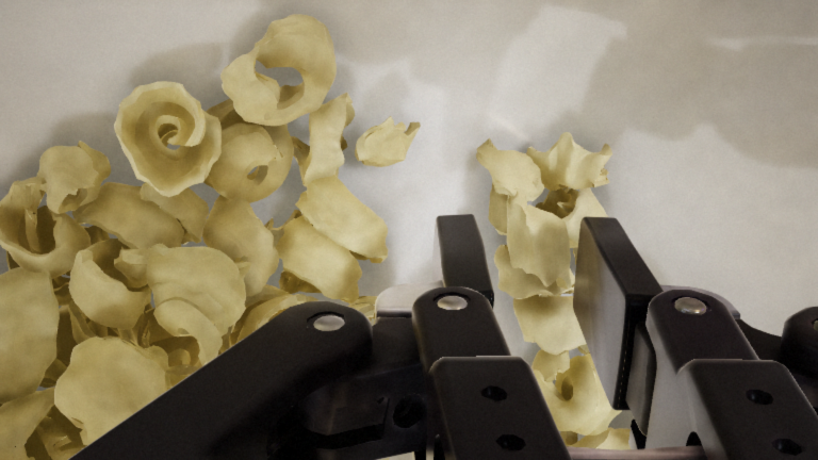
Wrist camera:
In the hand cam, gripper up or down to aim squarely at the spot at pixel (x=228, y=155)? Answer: Up.
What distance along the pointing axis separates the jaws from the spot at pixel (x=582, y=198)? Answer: 1.7 cm.
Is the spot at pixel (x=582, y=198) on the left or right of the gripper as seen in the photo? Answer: Right.
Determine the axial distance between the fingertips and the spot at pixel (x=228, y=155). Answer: 0.7 cm.
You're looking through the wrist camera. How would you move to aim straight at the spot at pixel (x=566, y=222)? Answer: 1.1 cm right / 0.4 cm up.
